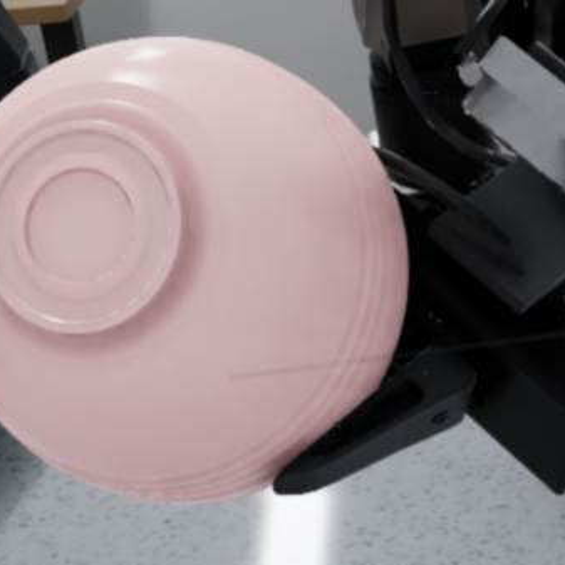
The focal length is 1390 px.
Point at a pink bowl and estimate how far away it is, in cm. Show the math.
Pixel: (93, 230)
Opposite edges: (10, 93), (325, 432)
Apparent size = √((325 − 10)² + (432 − 93)²) = 463 px
Actual size ≈ 13.0 cm
Depth = focal length × actual size / apparent size = 1390 × 13.0 / 463 = 39.0 cm
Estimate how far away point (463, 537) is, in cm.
58.5
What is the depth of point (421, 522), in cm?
59.7
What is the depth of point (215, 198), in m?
0.376
